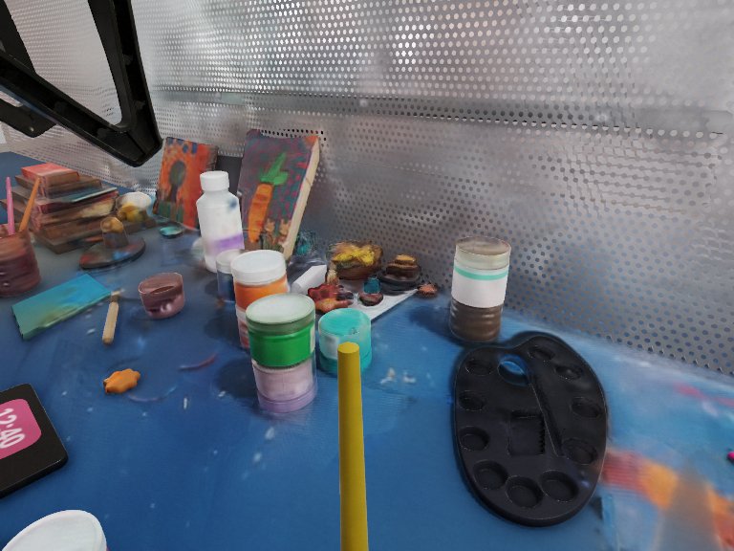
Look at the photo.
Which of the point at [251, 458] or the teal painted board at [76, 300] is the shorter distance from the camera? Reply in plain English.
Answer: The point at [251, 458] is closer.
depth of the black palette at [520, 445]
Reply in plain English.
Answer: The camera is 16.4 inches from the black palette at [520, 445].
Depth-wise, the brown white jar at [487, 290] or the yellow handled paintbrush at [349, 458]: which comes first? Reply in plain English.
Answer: It's the yellow handled paintbrush.
